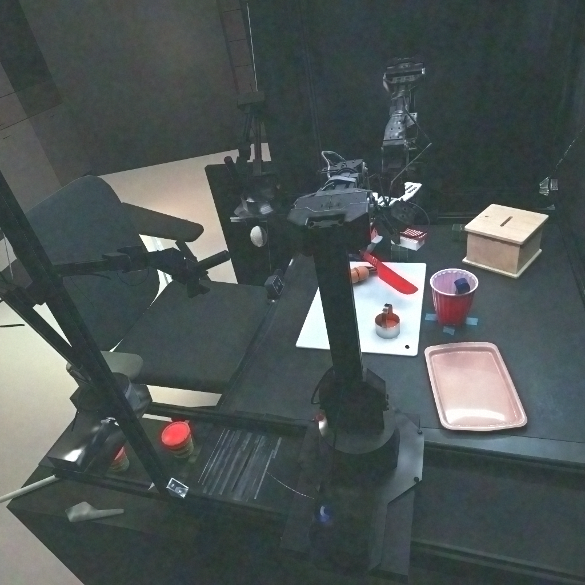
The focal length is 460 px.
Q: When you look at this picture and think about how far things are from the camera, which would you say is nearer, the wooden box located at <504, 254> or the surface at <307, 439>?
A: The surface at <307, 439>
Q: I'm trying to figure out how much farther back the flat tray located at <489, 388> is than the surface at <321, 568>. Any idea?
A: 244 mm
Q: How far is the surface at <502, 300> from where the picture was taken?
A: 1081 mm
Q: What's the range from the camera to the red plastic cup located at <449, 309>?
A: 991 mm
Q: does the silver metal container located at <393, 331> exceed 800 mm in distance from the camera
(Y/N)
A: Y
